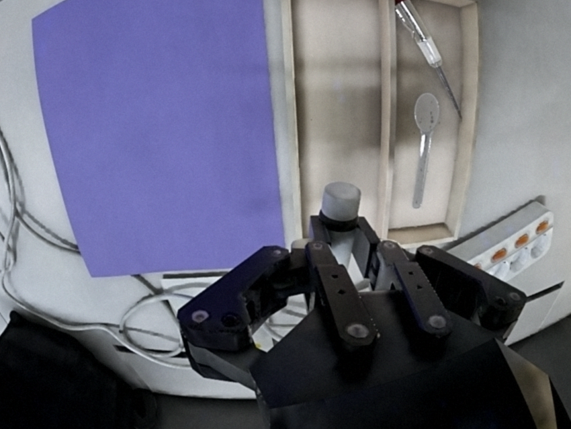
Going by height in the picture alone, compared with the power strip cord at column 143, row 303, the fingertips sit higher.
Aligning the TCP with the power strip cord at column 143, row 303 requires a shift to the left.
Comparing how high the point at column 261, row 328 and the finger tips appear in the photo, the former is lower.
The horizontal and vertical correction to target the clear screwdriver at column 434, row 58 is 0.103 m to the right and 0.124 m up.
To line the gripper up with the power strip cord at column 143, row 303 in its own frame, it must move 0.153 m down.
